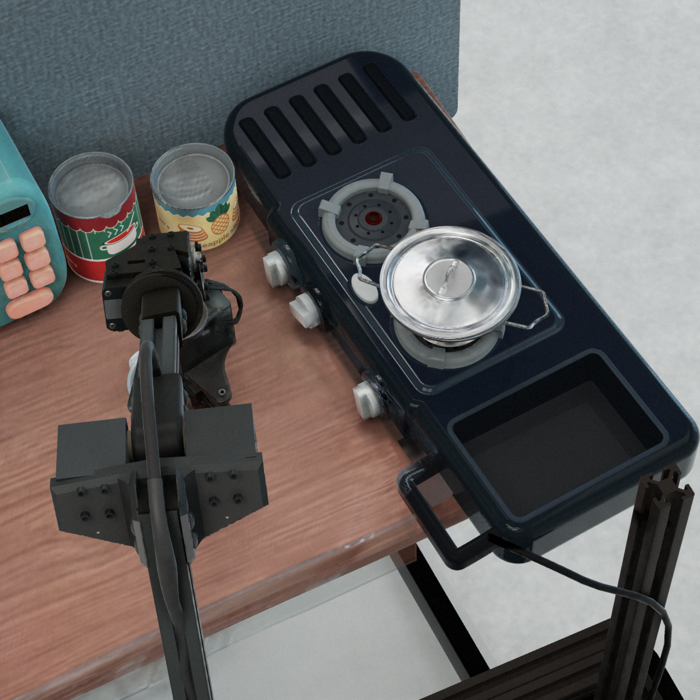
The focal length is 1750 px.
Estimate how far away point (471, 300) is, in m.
1.25
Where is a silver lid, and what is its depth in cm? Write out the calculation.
Position in the image: (475, 276)
Edge pixels: (379, 283), (519, 283)
Apparent size = 519 - 379 = 140 px
True size ~ 10.0 cm
Distance = focal length * true size / apparent size = 1750 * 10.0 / 140 = 125.0 cm
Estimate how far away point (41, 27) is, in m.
1.30
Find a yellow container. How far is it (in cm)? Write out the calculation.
Position in the image: (193, 170)
Edge pixels: (154, 202), (237, 192)
Apparent size = sqrt((237 - 154)**2 + (202 - 192)**2) = 84 px
True size ~ 6.5 cm
Distance = focal length * true size / apparent size = 1750 * 6.5 / 84 = 135.4 cm
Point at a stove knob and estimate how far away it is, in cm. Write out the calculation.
Position in the image: (281, 277)
Edge pixels: (270, 252), (281, 285)
Apparent size = sqrt((281 - 270)**2 + (285 - 252)**2) = 35 px
True size ~ 2.7 cm
Distance = focal length * true size / apparent size = 1750 * 2.7 / 35 = 135.0 cm
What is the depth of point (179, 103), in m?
1.43
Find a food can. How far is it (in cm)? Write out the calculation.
Position in the image: (95, 229)
Edge pixels: (58, 228), (138, 204)
Apparent size = sqrt((138 - 58)**2 + (228 - 204)**2) = 84 px
True size ~ 6.4 cm
Distance = focal length * true size / apparent size = 1750 * 6.4 / 84 = 133.3 cm
